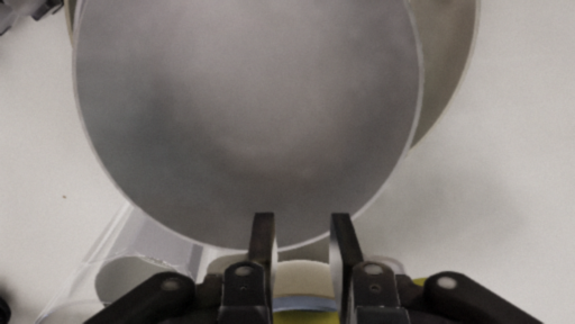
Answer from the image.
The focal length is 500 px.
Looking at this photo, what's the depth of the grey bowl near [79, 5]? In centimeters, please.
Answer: The grey bowl near [79, 5] is at a depth of 23.9 centimeters.
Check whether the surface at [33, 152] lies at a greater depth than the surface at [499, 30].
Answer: Yes
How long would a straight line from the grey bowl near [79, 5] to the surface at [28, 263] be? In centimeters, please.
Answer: The actual distance between the grey bowl near [79, 5] and the surface at [28, 263] is close to 27.5 centimeters.
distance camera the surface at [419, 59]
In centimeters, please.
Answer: Along the camera's viewing axis, the surface at [419, 59] is 22.3 centimeters out.
